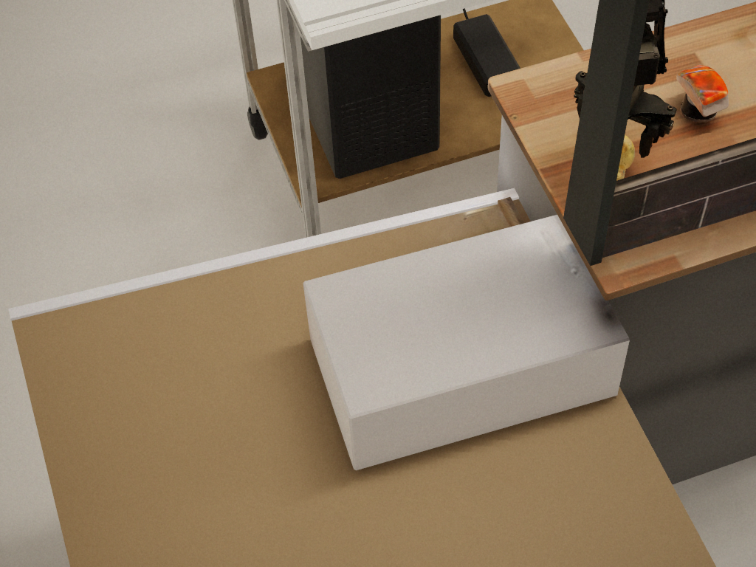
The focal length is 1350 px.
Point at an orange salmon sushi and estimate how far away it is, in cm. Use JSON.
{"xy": [693, 82], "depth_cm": 135.5}
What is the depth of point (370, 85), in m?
1.81
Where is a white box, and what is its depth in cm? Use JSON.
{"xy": [533, 334], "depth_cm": 126.8}
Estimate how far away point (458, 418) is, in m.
1.28
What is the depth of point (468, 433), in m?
1.31
